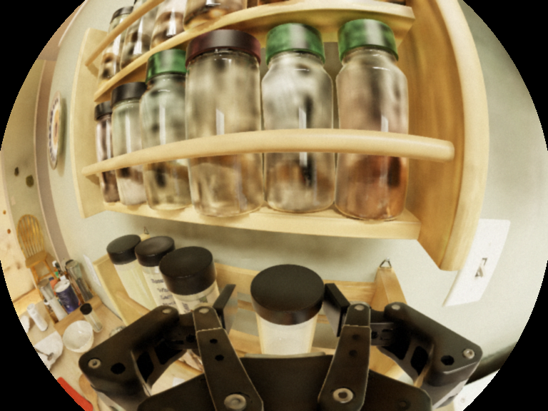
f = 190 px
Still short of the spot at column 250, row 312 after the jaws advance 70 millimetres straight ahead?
yes
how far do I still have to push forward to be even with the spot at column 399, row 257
22 millimetres
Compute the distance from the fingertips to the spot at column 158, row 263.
120 millimetres
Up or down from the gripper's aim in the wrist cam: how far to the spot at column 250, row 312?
down: 76 millimetres
